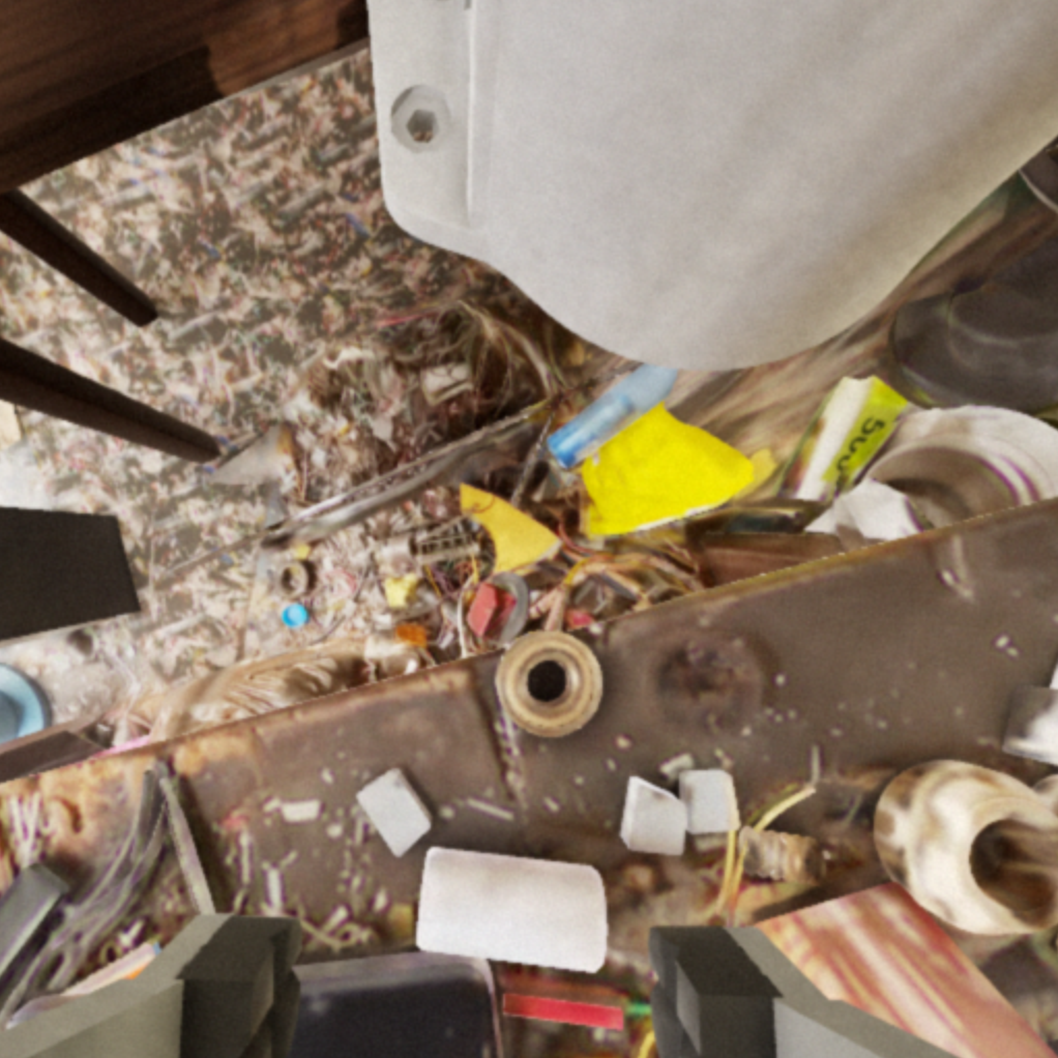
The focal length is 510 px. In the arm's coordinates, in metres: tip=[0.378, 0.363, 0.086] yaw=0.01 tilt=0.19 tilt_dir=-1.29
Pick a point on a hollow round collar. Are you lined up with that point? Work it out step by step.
Hollow round collar: pixel (996, 851)
Going straight down, the gripper lands at: (459, 720)
Error right in the picture ≈ 0.173 m
Error up in the picture ≈ -0.038 m
Picture right, in the arm's axes = (cos(yaw), sin(yaw)) = (cos(0.01), sin(0.01)) = (1.000, 0.010)
Picture up, in the arm's axes = (-sin(yaw), cos(yaw)) = (-0.010, 1.000)
Move = error right * picture right + error up * picture up = 0.173 * (1.000, 0.010) + (-0.038) * (-0.010, 1.000) = (0.173, -0.036) m
Goal = tip + move = (0.378, 0.363) + (0.173, -0.036) = (0.551, 0.327) m
Distance to move = sqrt(0.173^2 + (-0.036)^2) = 0.177 m
Lined up (within 0.02 m)? 0.177 >= 0.02, so no
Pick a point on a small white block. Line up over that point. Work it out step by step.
Small white block: pixel (644, 812)
Going straight down, the gripper lands at: (459, 720)
Error right in the picture ≈ 0.060 m
Error up in the picture ≈ -0.026 m
Picture right, in the arm's axes = (cos(yaw), sin(yaw)) = (cos(0.01), sin(0.01)) = (1.000, 0.010)
Picture up, in the arm's axes = (-sin(yaw), cos(yaw)) = (-0.010, 1.000)
Move = error right * picture right + error up * picture up = 0.060 * (1.000, 0.010) + (-0.026) * (-0.010, 1.000) = (0.060, -0.025) m
Goal = tip + move = (0.378, 0.363) + (0.060, -0.025) = (0.438, 0.338) m
Distance to move = sqrt(0.060^2 + (-0.025)^2) = 0.065 m
Lined up to begin with (within 0.02 m)? 0.065 >= 0.02, so no
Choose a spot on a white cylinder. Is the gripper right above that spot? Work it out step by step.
White cylinder: pixel (539, 930)
Going straight down, the gripper lands at: (459, 720)
Error right in the picture ≈ 0.021 m
Error up in the picture ≈ -0.050 m
Picture right, in the arm's axes = (cos(yaw), sin(yaw)) = (cos(0.01), sin(0.01)) = (1.000, 0.010)
Picture up, in the arm's axes = (-sin(yaw), cos(yaw)) = (-0.010, 1.000)
Move = error right * picture right + error up * picture up = 0.021 * (1.000, 0.010) + (-0.050) * (-0.010, 1.000) = (0.022, -0.050) m
Goal = tip + move = (0.378, 0.363) + (0.022, -0.050) = (0.400, 0.313) m
Distance to move = sqrt(0.022^2 + (-0.050)^2) = 0.055 m
Lined up (within 0.02 m)? 0.055 >= 0.02, so no
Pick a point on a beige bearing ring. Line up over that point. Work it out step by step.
Beige bearing ring: pixel (574, 663)
Going straight down, the gripper lands at: (459, 720)
Error right in the picture ≈ 0.039 m
Error up in the picture ≈ 0.022 m
Picture right, in the arm's axes = (cos(yaw), sin(yaw)) = (cos(0.01), sin(0.01)) = (1.000, 0.010)
Picture up, in the arm's axes = (-sin(yaw), cos(yaw)) = (-0.010, 1.000)
Move = error right * picture right + error up * picture up = 0.039 * (1.000, 0.010) + 0.022 * (-0.010, 1.000) = (0.039, 0.022) m
Goal = tip + move = (0.378, 0.363) + (0.039, 0.022) = (0.417, 0.385) m
Distance to move = sqrt(0.039^2 + 0.022^2) = 0.045 m
Lined up to begin with (within 0.02 m)? 0.045 >= 0.02, so no
